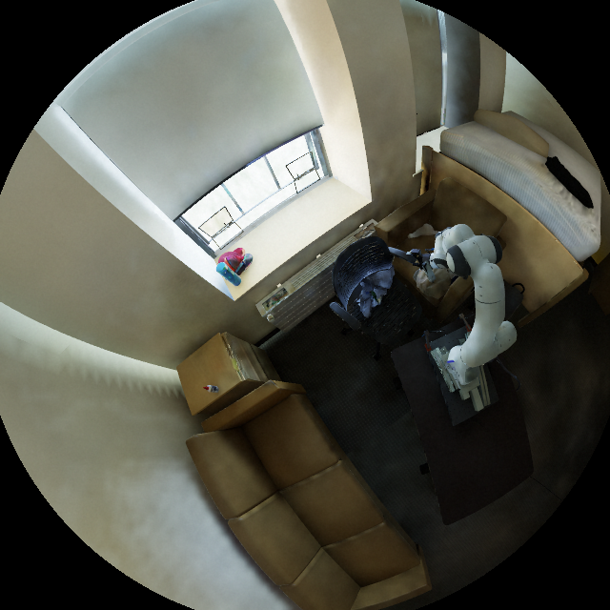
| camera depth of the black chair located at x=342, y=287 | 130.2 centimetres |
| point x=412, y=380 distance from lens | 99.0 centimetres |
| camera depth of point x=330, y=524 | 97.9 centimetres |
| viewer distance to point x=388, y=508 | 122.1 centimetres |
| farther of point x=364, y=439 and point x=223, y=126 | point x=364, y=439 |
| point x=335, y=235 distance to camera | 159.2 centimetres |
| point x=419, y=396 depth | 94.6 centimetres |
